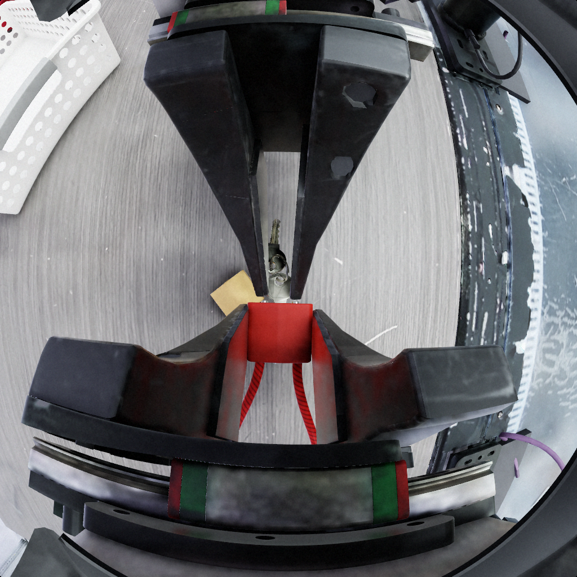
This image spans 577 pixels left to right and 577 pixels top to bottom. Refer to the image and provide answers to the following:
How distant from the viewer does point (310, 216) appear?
0.336 ft

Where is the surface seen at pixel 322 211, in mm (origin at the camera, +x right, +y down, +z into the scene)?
(12, -29, 100)

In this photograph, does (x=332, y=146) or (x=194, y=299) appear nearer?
(x=332, y=146)

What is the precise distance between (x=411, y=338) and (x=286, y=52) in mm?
222

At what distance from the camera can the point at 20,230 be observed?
7.26 inches

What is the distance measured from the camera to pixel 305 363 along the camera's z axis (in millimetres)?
214

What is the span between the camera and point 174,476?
0.088ft

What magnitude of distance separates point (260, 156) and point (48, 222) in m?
0.228

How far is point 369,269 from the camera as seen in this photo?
0.214m

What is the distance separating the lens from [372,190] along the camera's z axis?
0.690 feet

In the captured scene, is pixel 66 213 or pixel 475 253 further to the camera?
pixel 475 253

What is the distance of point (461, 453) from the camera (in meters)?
0.220

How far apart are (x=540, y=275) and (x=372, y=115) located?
0.313 meters

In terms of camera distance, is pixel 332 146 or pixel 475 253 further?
pixel 475 253

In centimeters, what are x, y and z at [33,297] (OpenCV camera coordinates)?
(-24.4, 0.9, 19.0)

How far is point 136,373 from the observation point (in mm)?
37

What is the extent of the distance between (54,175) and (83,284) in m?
0.114
